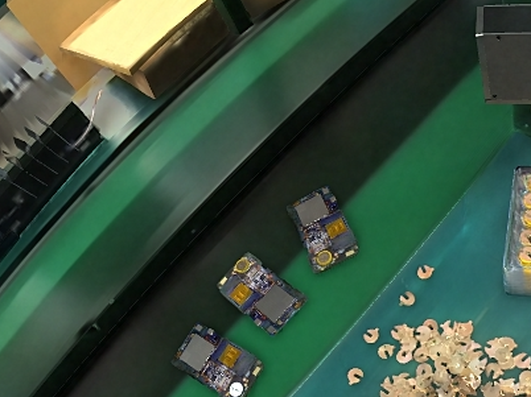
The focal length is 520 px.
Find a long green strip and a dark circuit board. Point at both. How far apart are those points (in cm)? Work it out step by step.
Long green strip: pixel (420, 139), depth: about 73.7 cm
Dark circuit board: pixel (226, 375), depth: about 63.5 cm
Difference across the image: about 41.6 cm
Depth difference = 73.7 - 63.5 = 10.2 cm
Distance = sqrt(difference across the image^2 + depth difference^2) = sqrt(41.6^2 + 10.2^2) = 42.8 cm
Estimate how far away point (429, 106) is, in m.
0.77
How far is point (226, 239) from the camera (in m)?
0.76
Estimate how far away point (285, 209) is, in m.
0.75
